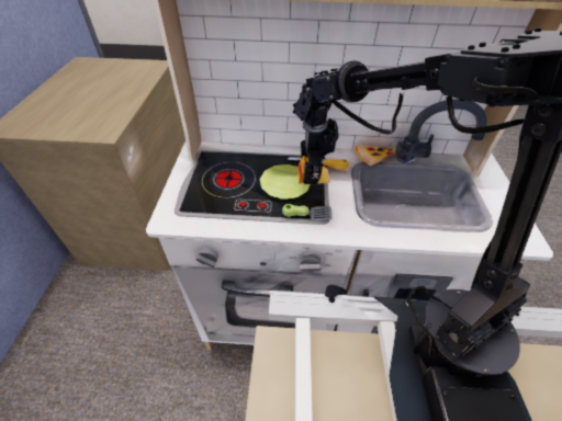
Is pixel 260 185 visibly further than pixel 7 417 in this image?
No

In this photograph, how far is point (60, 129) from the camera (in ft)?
2.626

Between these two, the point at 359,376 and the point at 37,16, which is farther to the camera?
the point at 37,16

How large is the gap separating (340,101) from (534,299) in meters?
1.002

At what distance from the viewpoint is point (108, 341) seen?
994mm

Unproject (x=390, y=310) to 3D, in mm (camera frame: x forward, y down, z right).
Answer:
(490, 149, 163)

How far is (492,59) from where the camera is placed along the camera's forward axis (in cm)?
21.4

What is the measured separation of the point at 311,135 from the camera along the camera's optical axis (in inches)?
20.49

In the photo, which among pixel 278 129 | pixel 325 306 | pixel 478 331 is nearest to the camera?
pixel 478 331

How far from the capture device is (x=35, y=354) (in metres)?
0.965

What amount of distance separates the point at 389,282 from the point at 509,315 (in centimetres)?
27.4

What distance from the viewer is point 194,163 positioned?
695mm

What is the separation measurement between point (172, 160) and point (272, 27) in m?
0.699

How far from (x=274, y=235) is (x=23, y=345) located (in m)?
0.936

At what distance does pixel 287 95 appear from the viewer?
0.657 metres

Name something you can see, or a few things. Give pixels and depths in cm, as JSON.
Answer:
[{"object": "oven knob", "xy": [305, 260], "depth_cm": 57.0}, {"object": "toy pizza slice", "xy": [368, 155], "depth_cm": 68.8}, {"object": "spatula", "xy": [301, 209], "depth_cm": 57.8}, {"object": "green plate", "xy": [282, 178], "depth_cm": 65.6}]

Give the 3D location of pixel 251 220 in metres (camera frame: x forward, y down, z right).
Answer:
(0.587, 0.019, -0.052)

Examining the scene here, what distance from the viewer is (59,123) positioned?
2.691 ft
